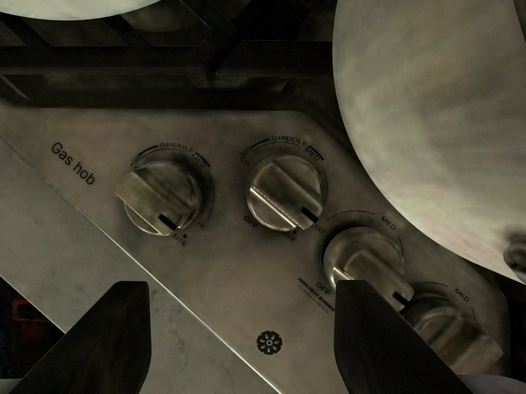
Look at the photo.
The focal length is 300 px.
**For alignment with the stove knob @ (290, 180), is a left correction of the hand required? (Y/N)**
N

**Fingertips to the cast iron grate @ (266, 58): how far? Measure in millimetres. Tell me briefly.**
122 mm in a straight line.

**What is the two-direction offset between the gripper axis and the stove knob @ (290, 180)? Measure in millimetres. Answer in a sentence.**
To center the stove knob @ (290, 180) on the tool axis, the gripper moves 21 mm to the right and 25 mm up.

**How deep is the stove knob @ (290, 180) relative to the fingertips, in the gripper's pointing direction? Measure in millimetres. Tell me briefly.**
Approx. 76 mm.

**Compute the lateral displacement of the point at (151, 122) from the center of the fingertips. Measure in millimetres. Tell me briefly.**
Just about 59 mm to the left.

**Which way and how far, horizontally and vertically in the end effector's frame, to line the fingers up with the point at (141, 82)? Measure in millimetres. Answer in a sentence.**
To center the point at (141, 82) on the tool axis, the gripper moves 77 mm to the left and 87 mm up.

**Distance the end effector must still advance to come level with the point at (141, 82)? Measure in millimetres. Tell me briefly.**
Approximately 155 mm.

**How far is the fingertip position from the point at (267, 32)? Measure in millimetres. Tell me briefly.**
142 mm.

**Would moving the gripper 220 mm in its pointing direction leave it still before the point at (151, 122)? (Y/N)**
N

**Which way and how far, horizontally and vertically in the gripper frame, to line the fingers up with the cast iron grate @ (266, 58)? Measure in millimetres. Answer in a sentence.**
It's 10 mm to the right and 85 mm up.

